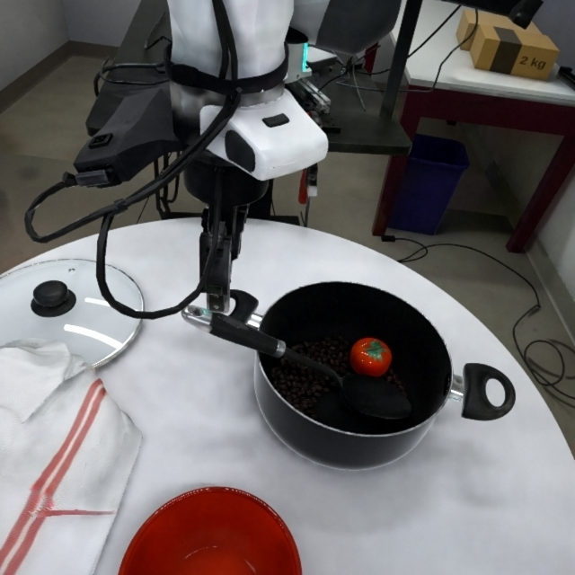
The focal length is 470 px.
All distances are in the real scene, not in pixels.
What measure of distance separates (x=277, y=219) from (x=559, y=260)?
48.27 inches

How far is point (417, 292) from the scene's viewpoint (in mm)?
837

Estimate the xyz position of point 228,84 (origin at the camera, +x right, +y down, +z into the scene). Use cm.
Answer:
(-3.9, -13.3, 31.0)

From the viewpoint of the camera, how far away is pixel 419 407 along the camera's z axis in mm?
641

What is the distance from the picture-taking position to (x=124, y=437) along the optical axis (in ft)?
1.867

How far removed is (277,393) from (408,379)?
24.3cm

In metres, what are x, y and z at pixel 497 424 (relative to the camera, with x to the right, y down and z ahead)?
(0.289, 0.189, 0.652)

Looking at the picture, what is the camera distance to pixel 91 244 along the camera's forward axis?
83.3 cm

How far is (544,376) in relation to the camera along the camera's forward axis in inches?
67.09

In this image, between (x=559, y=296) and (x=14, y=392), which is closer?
(x=14, y=392)

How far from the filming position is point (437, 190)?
211.0 centimetres

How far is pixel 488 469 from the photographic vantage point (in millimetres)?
601

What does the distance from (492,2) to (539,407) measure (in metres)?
0.629

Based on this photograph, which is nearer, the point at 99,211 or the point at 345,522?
the point at 99,211

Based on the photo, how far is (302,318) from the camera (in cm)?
70.1

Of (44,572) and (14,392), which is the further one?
(14,392)

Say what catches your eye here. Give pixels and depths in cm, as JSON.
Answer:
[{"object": "black spoon", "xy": [384, 394], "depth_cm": 65.6}, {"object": "parcel", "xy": [537, 59], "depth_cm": 185.9}, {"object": "black pot", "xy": [366, 444], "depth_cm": 50.7}, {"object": "red tomato", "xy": [378, 360], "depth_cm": 65.4}]

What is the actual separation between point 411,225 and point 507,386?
1787 mm
